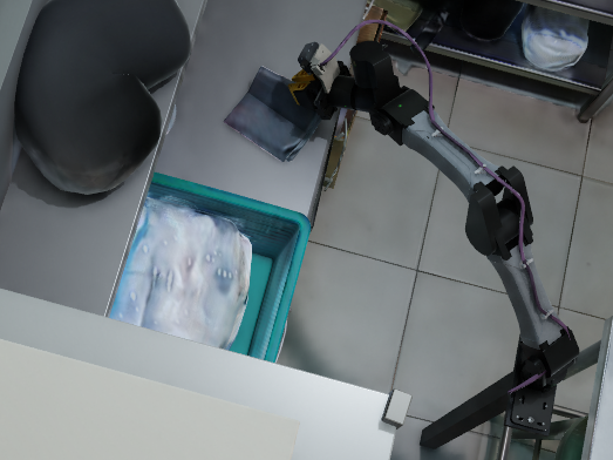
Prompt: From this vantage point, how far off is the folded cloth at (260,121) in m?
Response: 1.94 meters

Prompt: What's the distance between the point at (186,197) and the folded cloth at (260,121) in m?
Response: 0.28 meters

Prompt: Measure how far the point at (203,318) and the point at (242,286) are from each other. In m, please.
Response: 0.09 meters

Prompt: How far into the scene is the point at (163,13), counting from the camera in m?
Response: 1.51 meters

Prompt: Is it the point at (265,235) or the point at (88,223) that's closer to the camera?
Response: the point at (88,223)

